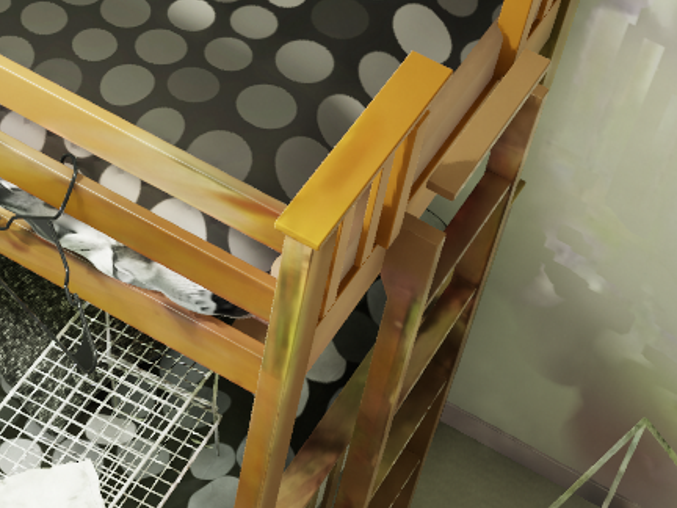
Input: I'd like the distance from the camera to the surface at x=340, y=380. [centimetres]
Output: That's 320 centimeters.
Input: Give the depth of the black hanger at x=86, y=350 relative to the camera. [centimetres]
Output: 227 centimeters from the camera.
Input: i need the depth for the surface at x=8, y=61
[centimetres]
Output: I'd say 225 centimeters.
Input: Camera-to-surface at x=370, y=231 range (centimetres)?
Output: The surface at x=370, y=231 sits about 246 centimeters away.
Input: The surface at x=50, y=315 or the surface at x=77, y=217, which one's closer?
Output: Looks like the surface at x=77, y=217.
